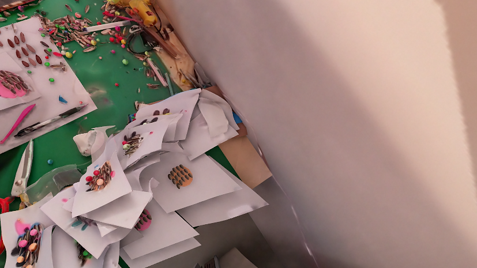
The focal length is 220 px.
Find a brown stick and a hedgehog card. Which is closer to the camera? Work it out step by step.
Brown stick: pixel (153, 35), depth ≈ 61.0 cm
Hedgehog card: pixel (32, 234), depth ≈ 40.2 cm
Compare the depths: 40.2 < 61.0
Closer: hedgehog card
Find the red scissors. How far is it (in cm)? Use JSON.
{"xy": [24, 172], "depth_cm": 46.1}
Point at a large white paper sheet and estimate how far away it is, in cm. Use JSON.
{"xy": [74, 90], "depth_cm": 53.8}
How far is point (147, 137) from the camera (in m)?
0.441
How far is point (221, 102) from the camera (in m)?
0.564
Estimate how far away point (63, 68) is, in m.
0.542
